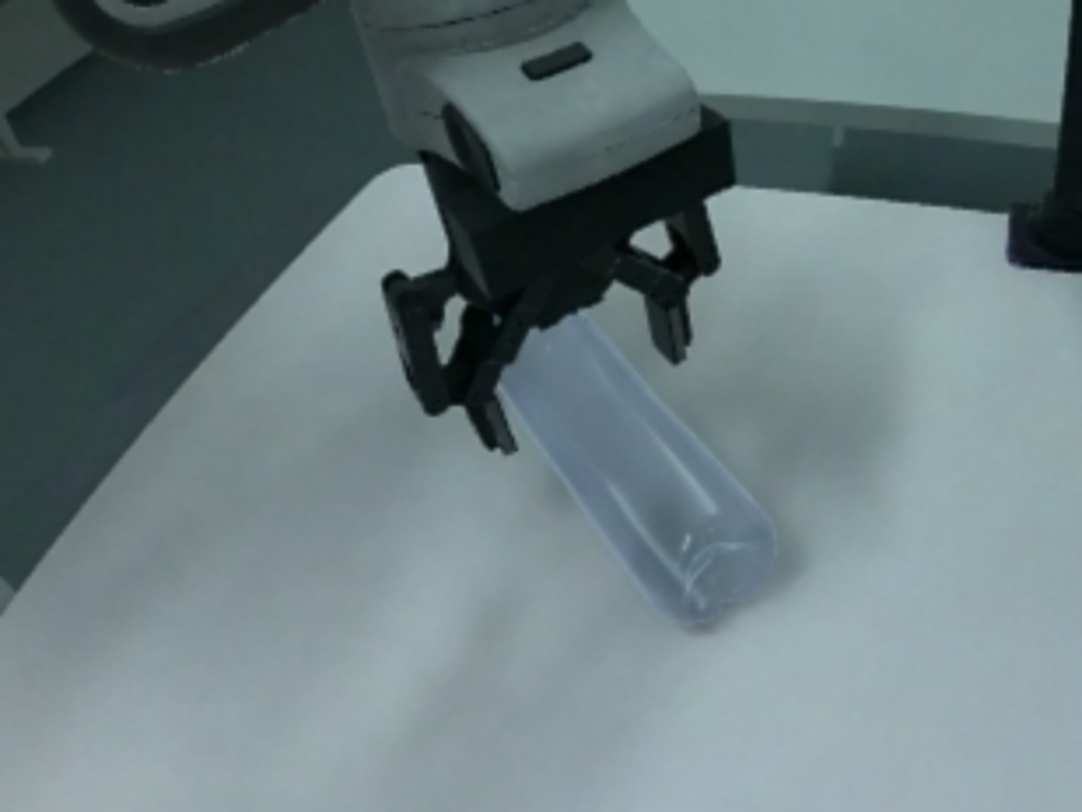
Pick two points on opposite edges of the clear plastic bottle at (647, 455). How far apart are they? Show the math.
Physical size ≈ 5.9 cm
Edge pixels: (584, 512), (683, 424)
Apparent size = √((683 − 584)² + (512 − 424)²) = 132 px
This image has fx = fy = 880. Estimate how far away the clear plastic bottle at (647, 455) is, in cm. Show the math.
Depth = focal length × physical size ÷ apparent size = 880 × 5.9 ÷ 132 = 39.3 cm
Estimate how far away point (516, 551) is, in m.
0.415
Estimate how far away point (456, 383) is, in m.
0.358
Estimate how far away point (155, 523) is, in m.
0.456
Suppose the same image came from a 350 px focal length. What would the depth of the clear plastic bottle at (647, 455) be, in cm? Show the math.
Depth = focal length × physical size ÷ apparent size = 350 × 5.9 ÷ 132 = 15.6 cm
